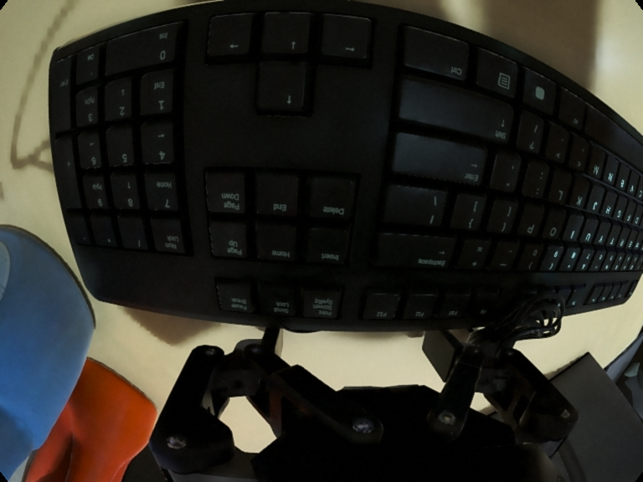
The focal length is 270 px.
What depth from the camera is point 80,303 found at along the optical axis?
0.448 ft

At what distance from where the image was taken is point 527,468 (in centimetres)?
2.6

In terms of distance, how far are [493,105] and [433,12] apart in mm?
49

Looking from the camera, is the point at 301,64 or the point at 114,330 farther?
the point at 114,330

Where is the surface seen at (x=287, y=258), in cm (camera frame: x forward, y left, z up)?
(10.6, 1.3, -0.7)

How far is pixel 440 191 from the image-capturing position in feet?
0.31

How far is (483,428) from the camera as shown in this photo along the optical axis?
6.2 centimetres

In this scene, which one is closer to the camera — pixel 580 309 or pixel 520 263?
pixel 520 263

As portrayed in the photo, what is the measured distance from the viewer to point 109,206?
9.4 centimetres

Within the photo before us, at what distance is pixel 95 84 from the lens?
2.97 inches

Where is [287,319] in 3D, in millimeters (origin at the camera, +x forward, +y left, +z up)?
(124, 16, -37)

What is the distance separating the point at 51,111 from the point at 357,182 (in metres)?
0.15

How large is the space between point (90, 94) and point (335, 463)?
0.15 metres

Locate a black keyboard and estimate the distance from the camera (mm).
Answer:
(464,223), 101 mm

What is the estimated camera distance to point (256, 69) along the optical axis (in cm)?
7.8

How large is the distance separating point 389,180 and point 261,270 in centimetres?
6.3

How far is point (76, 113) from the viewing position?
74mm

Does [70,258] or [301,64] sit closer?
[301,64]
